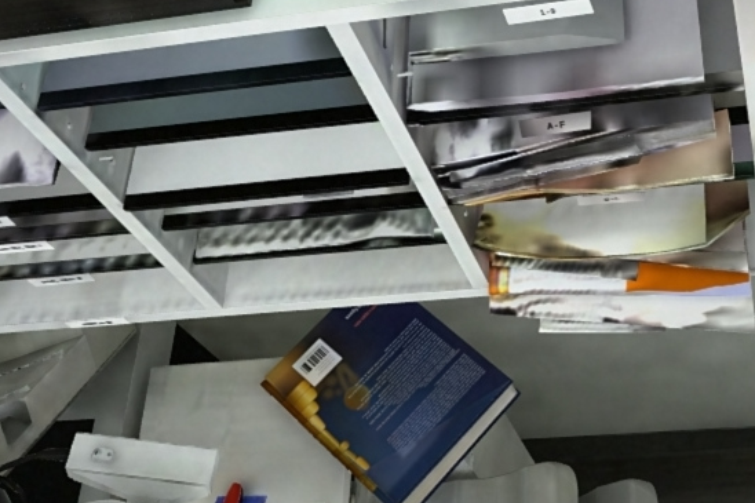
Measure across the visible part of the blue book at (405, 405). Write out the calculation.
Actual size: about 24.1 cm
Endpoints: (316, 325), (464, 457)
Size in the image = sqrt((464 - 316)^2 + (457 - 325)^2) = 198 px
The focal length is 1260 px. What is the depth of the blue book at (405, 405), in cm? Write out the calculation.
Distance = focal length * actual size / size in the image = 1260 * 24.1 / 198 = 153.4 cm
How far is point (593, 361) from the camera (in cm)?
201.8
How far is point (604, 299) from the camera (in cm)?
103.6
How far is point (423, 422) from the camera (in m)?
1.404
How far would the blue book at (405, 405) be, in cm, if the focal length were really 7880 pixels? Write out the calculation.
Distance = focal length * actual size / size in the image = 7880 * 24.1 / 198 = 959.1 cm
